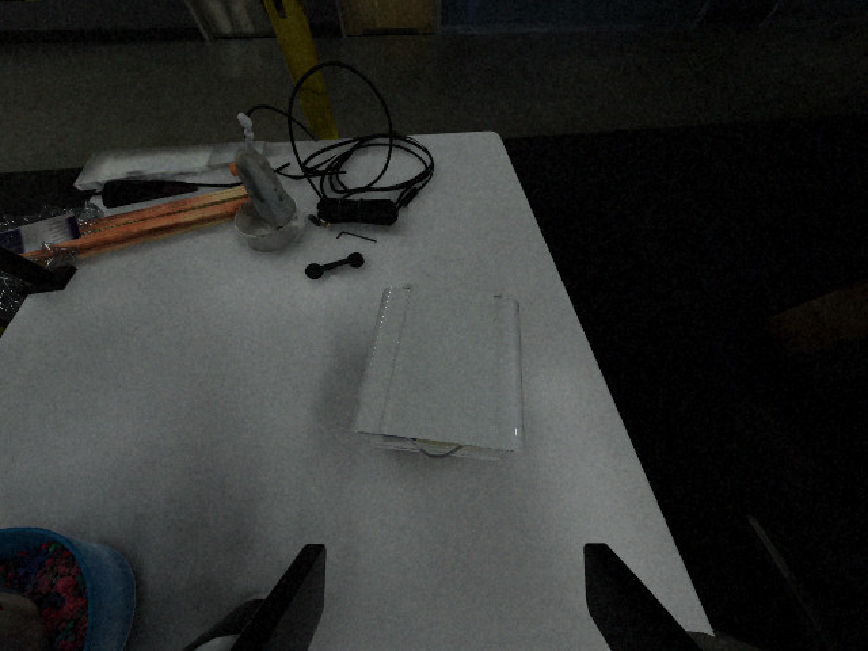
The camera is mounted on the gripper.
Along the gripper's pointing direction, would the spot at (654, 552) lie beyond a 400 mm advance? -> No
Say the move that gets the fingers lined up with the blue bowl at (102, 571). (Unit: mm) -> Left: 263 mm, down: 95 mm
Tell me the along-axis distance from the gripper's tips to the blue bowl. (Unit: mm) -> ~113 mm
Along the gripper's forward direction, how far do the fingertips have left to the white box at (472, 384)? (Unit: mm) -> ~77 mm
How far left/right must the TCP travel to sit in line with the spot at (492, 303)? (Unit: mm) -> Right: 41 mm
